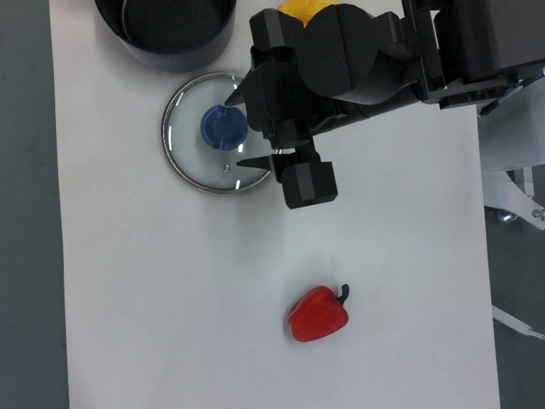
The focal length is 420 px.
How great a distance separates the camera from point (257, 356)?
58.0 centimetres

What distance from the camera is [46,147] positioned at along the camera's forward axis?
1293 millimetres

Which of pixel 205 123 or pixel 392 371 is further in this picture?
pixel 392 371

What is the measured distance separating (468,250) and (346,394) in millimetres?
271

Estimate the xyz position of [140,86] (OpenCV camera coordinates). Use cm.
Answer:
(-18.3, -16.4, 57.9)

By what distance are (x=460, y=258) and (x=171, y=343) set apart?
0.428 meters

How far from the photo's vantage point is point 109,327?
566 mm

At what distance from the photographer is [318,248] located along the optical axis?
0.591 meters

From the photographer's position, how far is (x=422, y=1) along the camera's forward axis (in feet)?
0.966

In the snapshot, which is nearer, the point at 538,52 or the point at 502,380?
the point at 538,52

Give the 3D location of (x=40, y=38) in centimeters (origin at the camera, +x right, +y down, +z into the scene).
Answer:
(-72.3, -51.7, 130.2)

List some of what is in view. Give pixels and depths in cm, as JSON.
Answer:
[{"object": "red bell pepper", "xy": [315, 322], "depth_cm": 53.0}]

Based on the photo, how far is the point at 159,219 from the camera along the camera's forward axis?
1.888 feet

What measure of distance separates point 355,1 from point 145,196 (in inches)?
16.23

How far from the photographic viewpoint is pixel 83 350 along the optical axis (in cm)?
56.2

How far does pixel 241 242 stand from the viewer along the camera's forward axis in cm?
58.3

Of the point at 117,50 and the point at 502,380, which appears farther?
the point at 502,380
